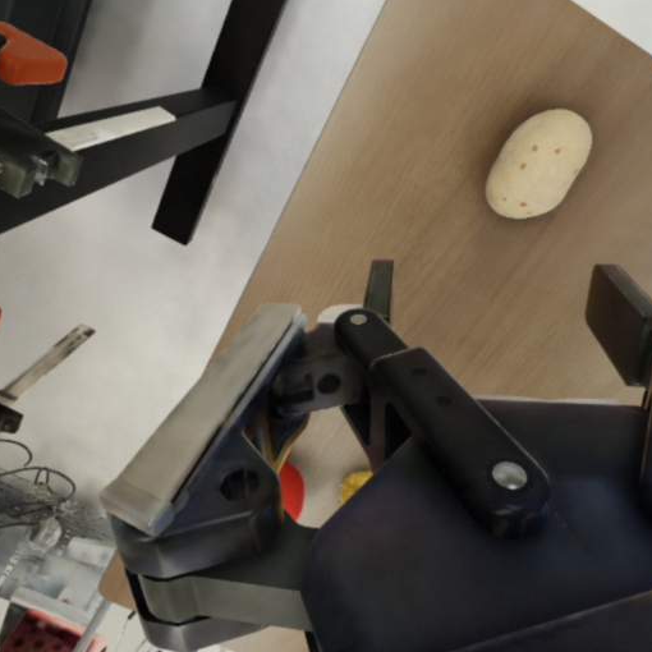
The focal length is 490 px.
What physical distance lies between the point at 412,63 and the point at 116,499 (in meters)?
0.24

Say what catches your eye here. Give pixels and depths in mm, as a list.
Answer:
- tan potato toy (512, 183): 232 mm

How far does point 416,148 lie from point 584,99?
9.3cm

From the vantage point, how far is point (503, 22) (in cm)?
22.0

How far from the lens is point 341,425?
0.38 m

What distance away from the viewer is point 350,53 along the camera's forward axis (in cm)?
85.3

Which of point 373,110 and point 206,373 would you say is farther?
point 373,110

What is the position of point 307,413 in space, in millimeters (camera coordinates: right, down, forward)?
(-4, 21, 125)

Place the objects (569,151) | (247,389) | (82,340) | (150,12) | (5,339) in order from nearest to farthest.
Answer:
(247,389)
(569,151)
(82,340)
(150,12)
(5,339)

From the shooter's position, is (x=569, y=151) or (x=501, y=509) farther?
(x=569, y=151)

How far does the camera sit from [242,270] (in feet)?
3.76

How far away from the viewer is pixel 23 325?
1.35m

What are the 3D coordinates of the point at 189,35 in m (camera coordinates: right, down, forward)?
(-0.255, -0.552, 0.896)

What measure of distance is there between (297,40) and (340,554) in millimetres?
973

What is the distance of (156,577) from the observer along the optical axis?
0.08m

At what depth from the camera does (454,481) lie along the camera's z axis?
0.245ft

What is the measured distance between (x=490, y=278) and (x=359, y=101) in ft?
0.43

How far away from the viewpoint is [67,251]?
3.968ft
